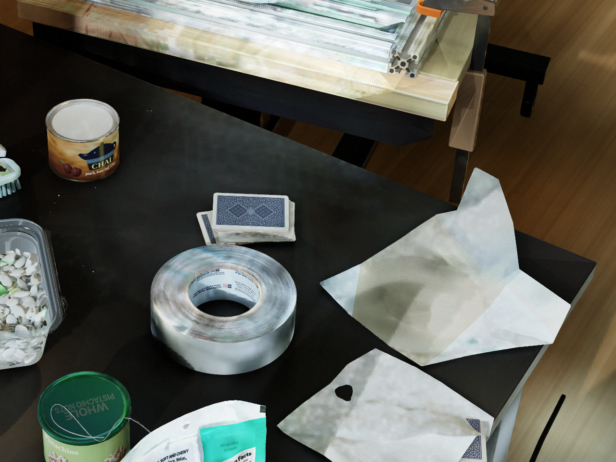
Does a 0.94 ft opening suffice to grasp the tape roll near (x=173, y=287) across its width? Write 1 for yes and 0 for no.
1
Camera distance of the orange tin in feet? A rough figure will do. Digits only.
6
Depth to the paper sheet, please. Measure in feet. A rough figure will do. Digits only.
5
